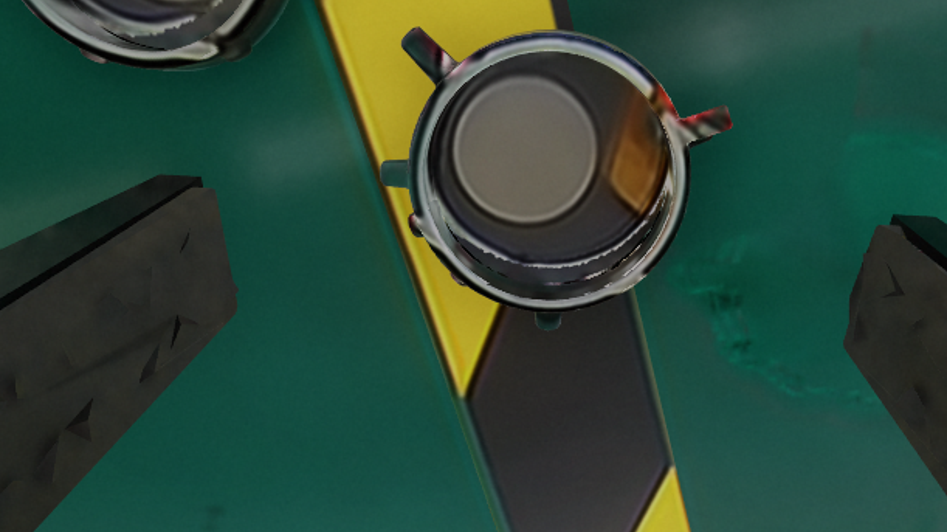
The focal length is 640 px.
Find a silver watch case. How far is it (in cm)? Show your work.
Position in the image: (510, 213)
Endpoints: (424, 104), (673, 238)
Size in the image = sqrt((673 - 424)^2 + (238 - 104)^2) = 283 px
True size ≈ 4.7 cm
Depth = focal length * true size / size in the image = 640 * 4.7 / 283 = 10.6 cm
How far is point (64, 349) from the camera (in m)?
0.046
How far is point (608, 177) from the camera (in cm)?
11.2
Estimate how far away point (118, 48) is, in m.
0.102
